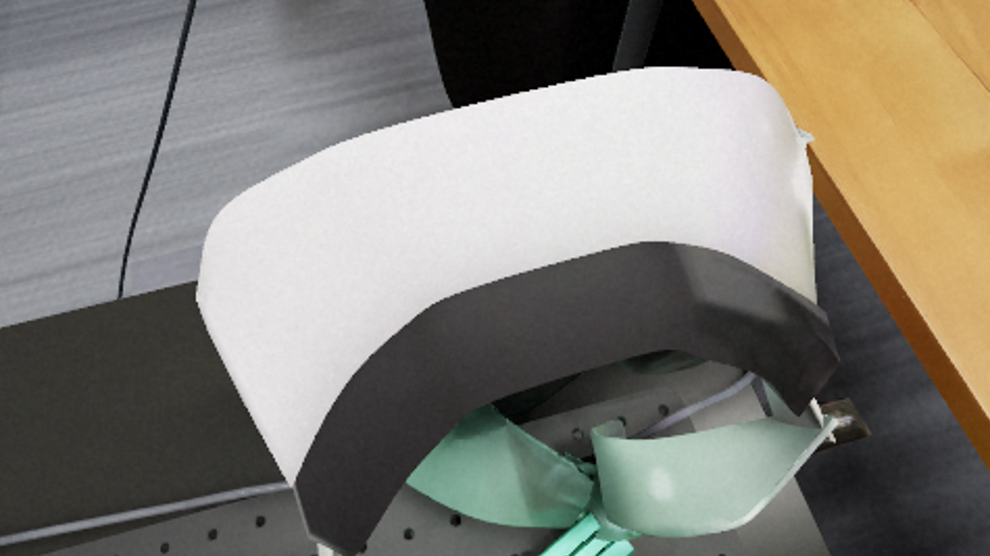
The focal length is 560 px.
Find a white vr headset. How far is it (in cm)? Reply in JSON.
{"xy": [378, 275], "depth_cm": 13.4}
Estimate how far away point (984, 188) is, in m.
0.37
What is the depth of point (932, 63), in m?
0.41
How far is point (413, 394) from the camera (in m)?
0.14
